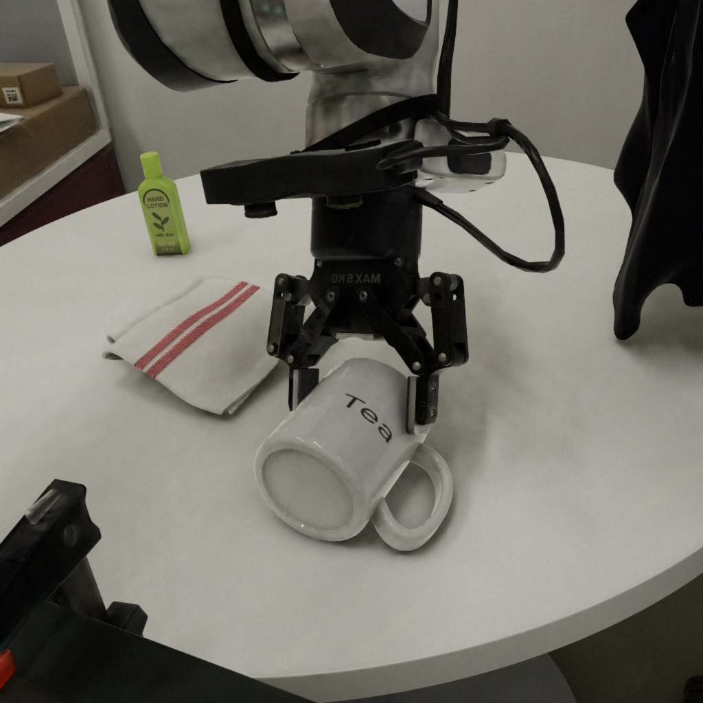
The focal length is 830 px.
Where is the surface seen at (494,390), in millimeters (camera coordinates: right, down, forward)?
(114, 31, 655)

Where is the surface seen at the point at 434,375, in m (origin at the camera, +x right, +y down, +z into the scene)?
(0.053, 0.016, 0.527)

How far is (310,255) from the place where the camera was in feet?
3.00

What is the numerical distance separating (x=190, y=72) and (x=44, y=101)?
0.97 meters

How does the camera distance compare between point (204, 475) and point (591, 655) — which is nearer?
point (204, 475)

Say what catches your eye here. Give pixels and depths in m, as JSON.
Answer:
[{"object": "green bottle", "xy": [158, 216], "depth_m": 0.922}, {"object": "white towel", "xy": [228, 347], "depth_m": 0.701}, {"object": "white mug", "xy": [328, 439], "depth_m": 0.490}, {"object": "small brown cardboard box", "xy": [33, 83], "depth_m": 1.322}]

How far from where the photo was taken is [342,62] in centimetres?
47.1

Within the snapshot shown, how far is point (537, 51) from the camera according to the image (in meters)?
1.33

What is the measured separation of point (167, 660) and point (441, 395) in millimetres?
382

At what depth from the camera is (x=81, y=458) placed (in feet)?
2.08

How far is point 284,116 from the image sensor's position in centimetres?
145.8

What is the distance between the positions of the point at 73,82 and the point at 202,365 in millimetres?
966

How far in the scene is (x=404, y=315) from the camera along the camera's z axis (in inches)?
21.36

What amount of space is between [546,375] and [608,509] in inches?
6.25

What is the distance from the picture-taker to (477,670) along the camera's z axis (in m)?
0.46

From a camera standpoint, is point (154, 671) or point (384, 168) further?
point (384, 168)

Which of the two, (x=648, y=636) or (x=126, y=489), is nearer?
(x=126, y=489)

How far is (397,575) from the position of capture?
499 millimetres
